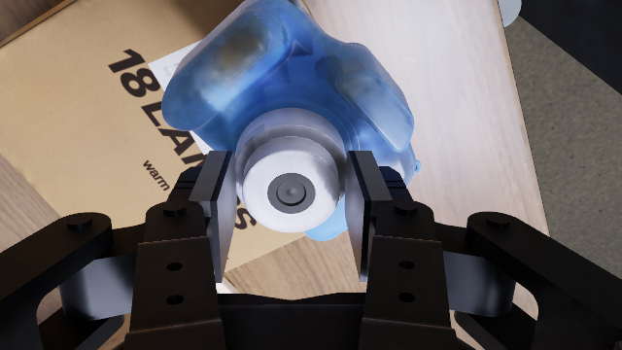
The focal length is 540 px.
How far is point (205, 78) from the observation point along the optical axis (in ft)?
0.50

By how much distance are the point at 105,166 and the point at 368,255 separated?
0.569ft

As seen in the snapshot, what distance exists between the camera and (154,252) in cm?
9.0

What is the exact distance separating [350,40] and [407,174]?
0.16 meters

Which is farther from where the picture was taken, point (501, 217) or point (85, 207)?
point (85, 207)

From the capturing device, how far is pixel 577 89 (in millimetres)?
1287

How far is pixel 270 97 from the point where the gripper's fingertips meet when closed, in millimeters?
30

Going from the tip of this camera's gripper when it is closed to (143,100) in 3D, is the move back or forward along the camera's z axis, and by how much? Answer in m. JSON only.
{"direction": "forward", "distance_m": 0.086}

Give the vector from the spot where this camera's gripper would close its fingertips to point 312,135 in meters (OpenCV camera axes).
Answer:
(0.006, -0.015, 0.001)

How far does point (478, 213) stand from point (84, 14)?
183 millimetres

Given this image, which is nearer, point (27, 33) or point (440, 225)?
point (440, 225)

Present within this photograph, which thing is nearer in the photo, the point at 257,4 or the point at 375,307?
the point at 375,307

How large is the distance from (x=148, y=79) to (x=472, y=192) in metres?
0.24

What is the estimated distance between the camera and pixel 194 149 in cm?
25.5

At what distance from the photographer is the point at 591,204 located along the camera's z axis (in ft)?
4.82

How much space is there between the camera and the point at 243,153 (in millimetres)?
158

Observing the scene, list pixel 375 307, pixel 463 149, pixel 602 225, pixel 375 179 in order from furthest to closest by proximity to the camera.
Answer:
pixel 602 225
pixel 463 149
pixel 375 179
pixel 375 307

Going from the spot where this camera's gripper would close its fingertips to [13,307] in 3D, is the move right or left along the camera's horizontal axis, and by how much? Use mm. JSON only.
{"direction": "left", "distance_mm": 43}

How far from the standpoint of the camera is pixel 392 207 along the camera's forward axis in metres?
0.12

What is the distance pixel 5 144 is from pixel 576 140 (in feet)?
4.52

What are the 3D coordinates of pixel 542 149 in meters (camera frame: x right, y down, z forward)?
(0.589, -0.065, 1.371)

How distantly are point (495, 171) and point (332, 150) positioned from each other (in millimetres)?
244

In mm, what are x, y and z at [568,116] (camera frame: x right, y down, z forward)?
(630, -144, 1324)

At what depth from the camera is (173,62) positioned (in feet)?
0.77

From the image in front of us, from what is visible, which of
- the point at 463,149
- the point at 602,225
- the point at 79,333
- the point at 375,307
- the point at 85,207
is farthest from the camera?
the point at 602,225

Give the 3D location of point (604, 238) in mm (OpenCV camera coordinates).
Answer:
(832, 181, 1533)

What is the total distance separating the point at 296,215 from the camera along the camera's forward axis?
16.0cm
